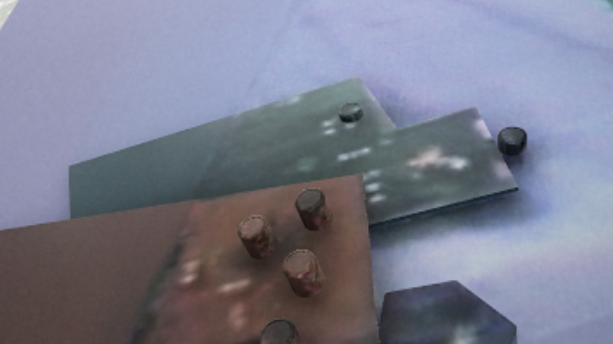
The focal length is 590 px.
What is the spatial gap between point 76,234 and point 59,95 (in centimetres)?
11.7

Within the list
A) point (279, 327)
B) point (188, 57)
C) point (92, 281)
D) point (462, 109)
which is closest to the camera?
point (279, 327)

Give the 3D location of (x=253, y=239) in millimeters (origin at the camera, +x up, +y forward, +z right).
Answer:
(-18, 162, -14)

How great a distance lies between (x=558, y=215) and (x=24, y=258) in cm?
17.0

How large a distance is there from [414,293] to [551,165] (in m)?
0.065

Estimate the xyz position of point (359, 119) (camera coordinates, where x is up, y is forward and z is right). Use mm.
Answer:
(19, 214, 19)

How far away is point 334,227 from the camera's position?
0.167 meters

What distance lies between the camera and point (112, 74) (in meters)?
0.296

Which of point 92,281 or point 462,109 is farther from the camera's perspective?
point 462,109

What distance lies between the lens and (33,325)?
0.177 metres

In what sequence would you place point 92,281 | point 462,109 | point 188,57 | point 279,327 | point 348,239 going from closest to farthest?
point 279,327, point 348,239, point 92,281, point 462,109, point 188,57

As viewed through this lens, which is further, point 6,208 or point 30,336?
point 6,208

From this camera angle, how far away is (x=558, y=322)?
5.54 inches

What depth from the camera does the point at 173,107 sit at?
0.258 metres

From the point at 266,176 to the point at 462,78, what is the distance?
84 mm

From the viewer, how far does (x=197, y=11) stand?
328mm

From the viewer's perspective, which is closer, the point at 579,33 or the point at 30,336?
the point at 30,336

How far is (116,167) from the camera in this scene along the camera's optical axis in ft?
0.756

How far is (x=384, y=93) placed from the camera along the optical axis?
0.226 metres

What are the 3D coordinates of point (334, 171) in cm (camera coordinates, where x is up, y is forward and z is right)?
(0.0, 19.7, 1.0)

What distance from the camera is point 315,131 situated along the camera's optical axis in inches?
8.47

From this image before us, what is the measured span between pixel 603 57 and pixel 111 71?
0.226m

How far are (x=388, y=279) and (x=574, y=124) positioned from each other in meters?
0.083
